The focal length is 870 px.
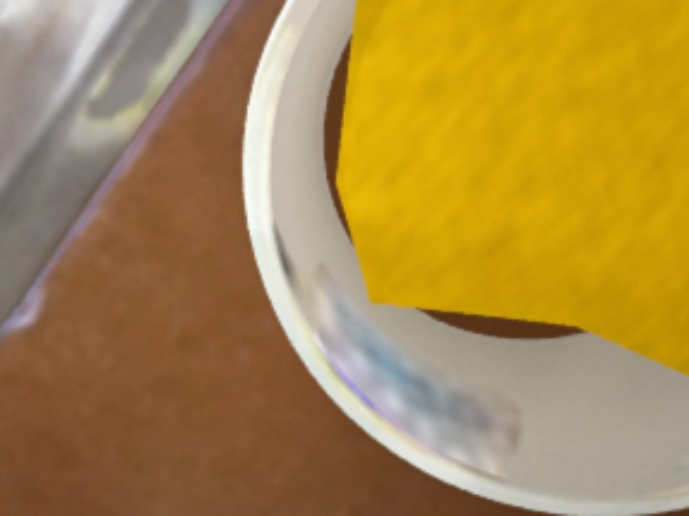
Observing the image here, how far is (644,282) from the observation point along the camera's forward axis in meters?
0.164

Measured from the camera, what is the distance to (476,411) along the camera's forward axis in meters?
0.169

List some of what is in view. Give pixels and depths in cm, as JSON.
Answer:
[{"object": "yellow sponge", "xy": [572, 37], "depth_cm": 14.8}]

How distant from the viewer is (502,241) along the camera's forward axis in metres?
0.158

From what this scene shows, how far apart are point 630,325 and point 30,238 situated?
133mm

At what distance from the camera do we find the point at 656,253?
16.3 centimetres

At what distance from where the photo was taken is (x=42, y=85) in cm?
20.1

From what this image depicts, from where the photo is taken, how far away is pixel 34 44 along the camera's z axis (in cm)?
20.0

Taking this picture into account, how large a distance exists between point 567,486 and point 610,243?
0.042 m

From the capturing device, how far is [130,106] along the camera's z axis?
0.195 m

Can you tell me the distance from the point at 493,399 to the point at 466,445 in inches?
0.76

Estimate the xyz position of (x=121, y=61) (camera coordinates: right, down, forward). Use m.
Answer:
(-0.052, -0.045, 0.192)

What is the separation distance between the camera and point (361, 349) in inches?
6.25

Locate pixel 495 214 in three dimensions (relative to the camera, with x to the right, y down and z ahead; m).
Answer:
(0.026, -0.008, 0.156)

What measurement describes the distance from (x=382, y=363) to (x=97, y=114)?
0.089 m
